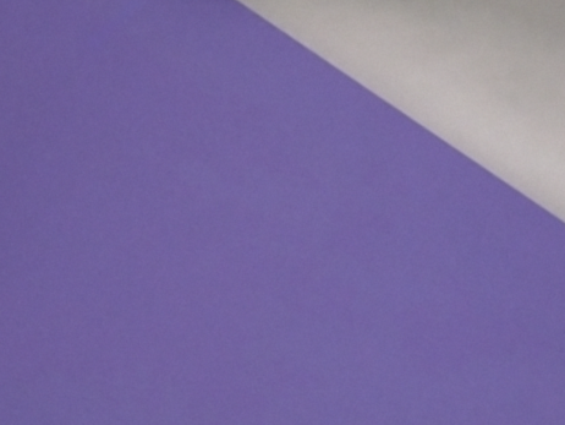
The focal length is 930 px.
The surface at x=310, y=66 is at a depth of 19.4 centimetres.
The distance between the lens and the surface at x=5, y=16 is 22.8 centimetres.
The surface at x=125, y=414 has a depth from the camera of 14.6 centimetres.
The 3D distance between the surface at x=5, y=16 and the surface at x=468, y=283 comes to 13.6 centimetres.
Ranking the surface at x=288, y=18 and the surface at x=18, y=321 by depth, the farther comes out as the surface at x=288, y=18.
